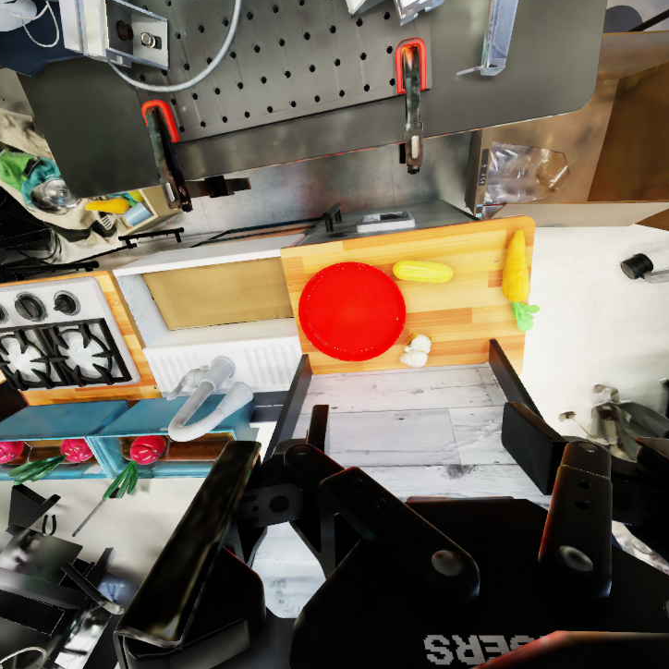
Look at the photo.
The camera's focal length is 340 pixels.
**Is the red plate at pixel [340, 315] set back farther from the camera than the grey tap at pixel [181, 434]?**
yes

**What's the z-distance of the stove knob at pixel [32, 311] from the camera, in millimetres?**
It's roughly 651 mm from the lens.

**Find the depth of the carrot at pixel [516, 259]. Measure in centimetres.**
The carrot at pixel [516, 259] sits about 50.5 cm away.

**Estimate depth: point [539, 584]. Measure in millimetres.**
Approximately 67 mm.

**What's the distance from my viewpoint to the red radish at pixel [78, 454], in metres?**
The red radish at pixel [78, 454] sits about 0.604 m away.

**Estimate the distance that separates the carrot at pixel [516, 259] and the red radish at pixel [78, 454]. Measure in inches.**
Somewhere around 31.0 in.

